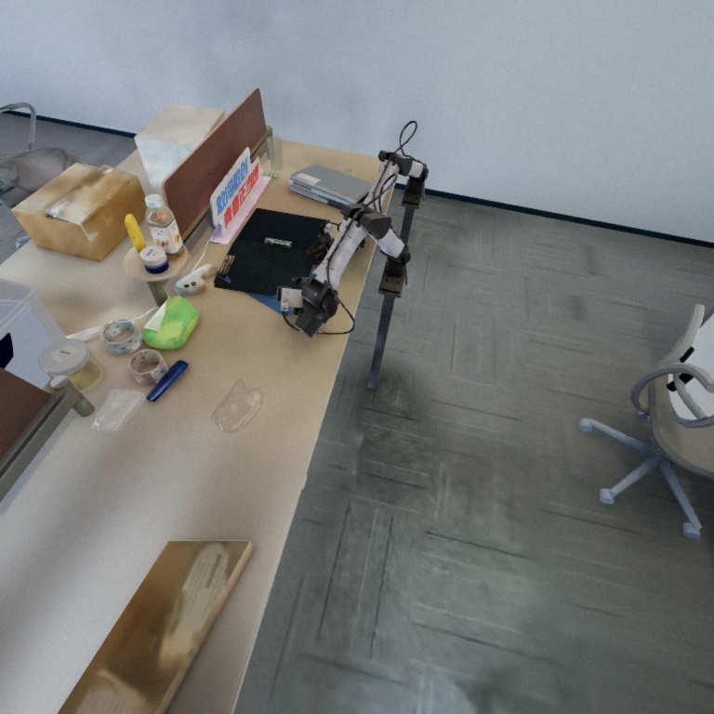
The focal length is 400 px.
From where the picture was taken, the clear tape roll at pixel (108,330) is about 1.15 m away.
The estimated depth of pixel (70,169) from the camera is 1.42 m.
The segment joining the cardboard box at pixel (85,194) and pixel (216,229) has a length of 0.42 m.
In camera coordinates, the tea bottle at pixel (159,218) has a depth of 1.07 m.
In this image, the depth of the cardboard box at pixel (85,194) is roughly 1.32 m.
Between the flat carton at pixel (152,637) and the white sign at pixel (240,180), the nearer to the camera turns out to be the flat carton.
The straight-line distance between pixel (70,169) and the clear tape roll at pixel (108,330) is 0.72 m.
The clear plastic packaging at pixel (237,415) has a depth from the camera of 1.04 m.
